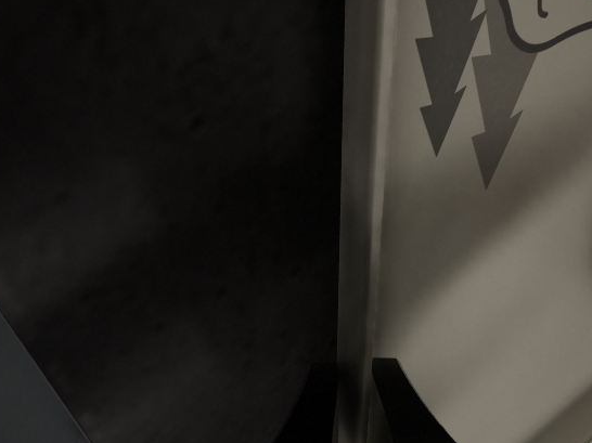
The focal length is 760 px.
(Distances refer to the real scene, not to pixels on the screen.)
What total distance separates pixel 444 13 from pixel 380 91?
33 mm

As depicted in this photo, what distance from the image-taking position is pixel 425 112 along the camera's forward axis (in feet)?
0.47

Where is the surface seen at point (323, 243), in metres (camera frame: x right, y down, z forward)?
(0.007, 0.005, 0.179)

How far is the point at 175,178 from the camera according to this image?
135 mm

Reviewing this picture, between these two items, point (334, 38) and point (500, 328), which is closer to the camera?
point (334, 38)

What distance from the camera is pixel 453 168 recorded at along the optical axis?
6.29 inches

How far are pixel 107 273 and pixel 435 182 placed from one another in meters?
0.07

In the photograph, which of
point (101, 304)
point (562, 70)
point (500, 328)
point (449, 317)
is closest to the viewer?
point (101, 304)

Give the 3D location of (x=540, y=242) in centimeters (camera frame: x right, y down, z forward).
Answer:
(6.8, 0.6, 20.9)

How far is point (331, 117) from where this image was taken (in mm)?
155

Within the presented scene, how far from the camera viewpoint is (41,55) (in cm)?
10.5

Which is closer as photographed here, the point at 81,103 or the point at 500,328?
the point at 81,103

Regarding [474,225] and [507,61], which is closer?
[507,61]

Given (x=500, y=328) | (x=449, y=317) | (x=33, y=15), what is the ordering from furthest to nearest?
1. (x=500, y=328)
2. (x=449, y=317)
3. (x=33, y=15)

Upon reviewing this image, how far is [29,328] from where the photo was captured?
132 millimetres

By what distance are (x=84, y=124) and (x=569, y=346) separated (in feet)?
0.70

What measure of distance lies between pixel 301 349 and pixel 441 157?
2.82 inches

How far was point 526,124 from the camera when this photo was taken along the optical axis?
17.0cm

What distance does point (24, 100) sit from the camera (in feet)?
0.35

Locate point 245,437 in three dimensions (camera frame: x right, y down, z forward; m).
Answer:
(-0.014, 0.059, 0.207)

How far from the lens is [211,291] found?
0.16 meters

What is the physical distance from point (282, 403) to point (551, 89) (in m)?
0.11
